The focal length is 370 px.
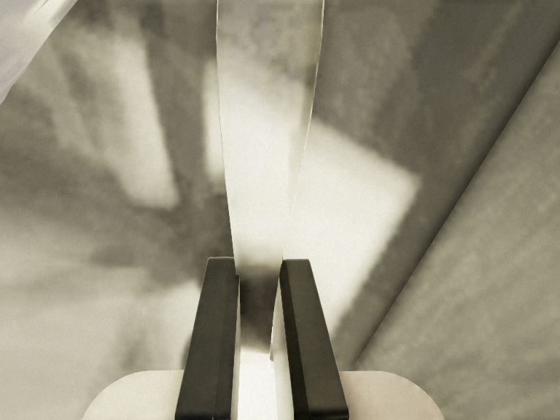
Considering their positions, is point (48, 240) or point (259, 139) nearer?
point (259, 139)

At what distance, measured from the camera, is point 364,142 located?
0.10 meters

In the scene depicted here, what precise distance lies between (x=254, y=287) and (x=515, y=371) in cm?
7.2

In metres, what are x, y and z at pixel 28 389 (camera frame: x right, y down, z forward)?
(-0.066, 0.047, 0.091)

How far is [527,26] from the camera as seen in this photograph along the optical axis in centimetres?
11.0

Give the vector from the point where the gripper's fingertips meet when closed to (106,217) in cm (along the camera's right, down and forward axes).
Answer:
(-3.6, -1.7, 0.5)

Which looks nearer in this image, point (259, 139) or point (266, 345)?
point (259, 139)

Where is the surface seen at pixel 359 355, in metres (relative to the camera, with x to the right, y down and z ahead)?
(0.028, 0.052, 0.133)

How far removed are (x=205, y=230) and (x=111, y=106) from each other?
3.7 cm

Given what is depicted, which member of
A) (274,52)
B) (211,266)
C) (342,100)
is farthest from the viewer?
(342,100)

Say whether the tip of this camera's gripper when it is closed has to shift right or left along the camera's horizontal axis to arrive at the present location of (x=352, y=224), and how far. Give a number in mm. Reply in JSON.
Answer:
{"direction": "right", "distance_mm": 27}

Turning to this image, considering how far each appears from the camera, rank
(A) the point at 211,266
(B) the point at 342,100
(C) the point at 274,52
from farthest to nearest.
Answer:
1. (B) the point at 342,100
2. (A) the point at 211,266
3. (C) the point at 274,52

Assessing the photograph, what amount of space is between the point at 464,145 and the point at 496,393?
0.226 feet

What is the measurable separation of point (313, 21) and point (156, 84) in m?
0.05

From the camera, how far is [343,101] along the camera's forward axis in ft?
0.32

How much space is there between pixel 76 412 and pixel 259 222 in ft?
0.28

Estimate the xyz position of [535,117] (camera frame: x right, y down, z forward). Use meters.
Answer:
(0.074, -0.027, 0.113)

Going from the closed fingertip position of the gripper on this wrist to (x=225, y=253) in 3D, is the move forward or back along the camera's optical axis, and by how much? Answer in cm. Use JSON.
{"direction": "forward", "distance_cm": 2.0}

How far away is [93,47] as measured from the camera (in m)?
0.07

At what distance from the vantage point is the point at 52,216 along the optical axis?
79 millimetres

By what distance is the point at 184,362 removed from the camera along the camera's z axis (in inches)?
4.20

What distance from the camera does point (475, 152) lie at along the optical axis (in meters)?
0.12

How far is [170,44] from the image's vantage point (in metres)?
0.08

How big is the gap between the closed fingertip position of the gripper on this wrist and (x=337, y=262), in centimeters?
4.2

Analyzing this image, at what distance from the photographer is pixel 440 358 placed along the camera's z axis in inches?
4.33

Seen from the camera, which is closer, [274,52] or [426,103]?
[274,52]

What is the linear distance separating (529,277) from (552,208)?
1.9cm
